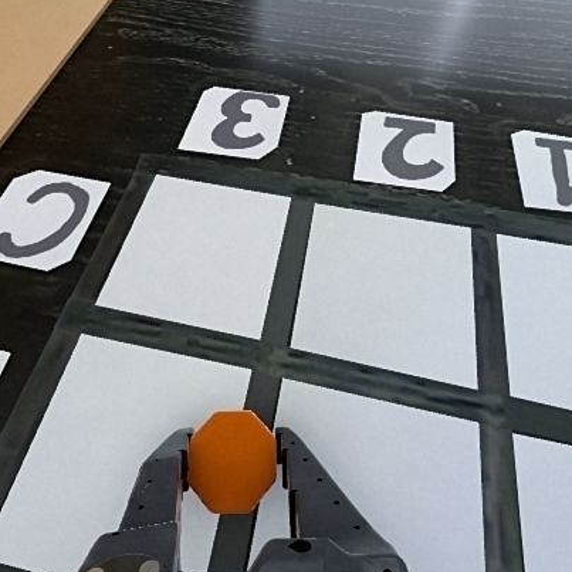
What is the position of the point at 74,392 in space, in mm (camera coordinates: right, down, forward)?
(-97, 44, 195)

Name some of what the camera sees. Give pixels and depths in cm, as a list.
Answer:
- orange octagonal token (243, 469): 14.8 cm

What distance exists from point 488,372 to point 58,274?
0.718 ft

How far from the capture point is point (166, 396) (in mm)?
196

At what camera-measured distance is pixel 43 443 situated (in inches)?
7.38

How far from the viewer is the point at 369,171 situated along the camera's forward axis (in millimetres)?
245

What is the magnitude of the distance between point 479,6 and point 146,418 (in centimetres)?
38.4

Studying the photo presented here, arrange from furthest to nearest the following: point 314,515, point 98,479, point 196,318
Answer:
point 196,318, point 98,479, point 314,515

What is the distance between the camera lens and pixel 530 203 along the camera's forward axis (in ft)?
0.785

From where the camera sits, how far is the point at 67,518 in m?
0.179

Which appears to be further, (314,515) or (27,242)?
(27,242)

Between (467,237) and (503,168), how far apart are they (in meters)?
0.060

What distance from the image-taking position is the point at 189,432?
15.6cm

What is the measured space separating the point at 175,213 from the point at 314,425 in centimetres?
13.2

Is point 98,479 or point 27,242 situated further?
point 27,242

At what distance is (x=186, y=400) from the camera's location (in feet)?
0.641

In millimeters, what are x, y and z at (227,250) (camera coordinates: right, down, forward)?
(-33, -23, 223)

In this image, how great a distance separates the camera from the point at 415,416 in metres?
0.196
